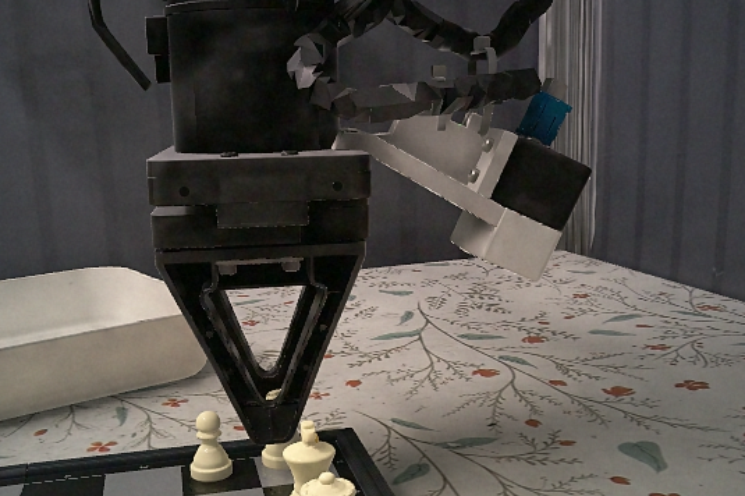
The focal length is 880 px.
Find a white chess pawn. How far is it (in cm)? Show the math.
Location: (213, 454)
Edges: (211, 411), (211, 481)
Size in pixels = 481 − 411 = 70 px
Actual size ≈ 2.5 cm
Distance from the camera = focal length × actual size ÷ size in pixels = 880 × 2.5 ÷ 70 = 31.4 cm
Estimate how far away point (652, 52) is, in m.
0.777
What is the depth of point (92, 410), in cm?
46.0
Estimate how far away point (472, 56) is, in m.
0.315
